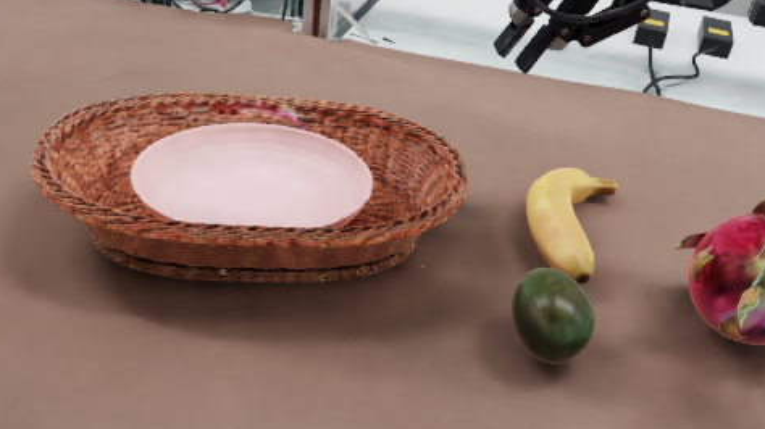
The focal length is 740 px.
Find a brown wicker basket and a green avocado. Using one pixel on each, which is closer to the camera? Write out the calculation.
Brown wicker basket: pixel (94, 187), depth ≈ 62.8 cm
Green avocado: pixel (565, 308), depth ≈ 50.7 cm
Comparison: 50.7 < 62.8
Closer to the camera: green avocado
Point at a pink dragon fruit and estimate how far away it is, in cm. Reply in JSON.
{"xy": [760, 262], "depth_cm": 51.4}
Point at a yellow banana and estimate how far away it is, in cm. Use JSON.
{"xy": [551, 239], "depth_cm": 63.7}
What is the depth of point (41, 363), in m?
0.48
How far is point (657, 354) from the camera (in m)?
0.57
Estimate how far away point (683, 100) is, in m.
1.09
